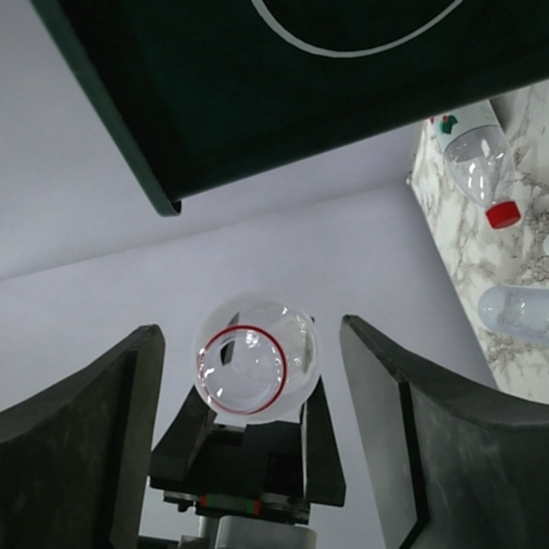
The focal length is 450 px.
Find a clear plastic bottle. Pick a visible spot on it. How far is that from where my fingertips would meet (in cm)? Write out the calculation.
Where the fingertips would meet: at (248, 318), depth ≈ 14.0 cm
Clear plastic bottle: at (278, 374), depth ≈ 14.5 cm
Forward = object depth - fingertip depth = 14.5 - 14.0 = 0.5 cm
Right of the fingertips ≈ 0.9 cm
Down from the fingertips ≈ 1.9 cm
Total distance = sqrt(forward^2 + right^2 + down^2) = sqrt(0.5^2 + 0.9^2 + 1.9^2) = 2.2 cm
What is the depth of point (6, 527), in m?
0.065
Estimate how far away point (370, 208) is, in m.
0.899
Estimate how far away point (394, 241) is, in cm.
85.5
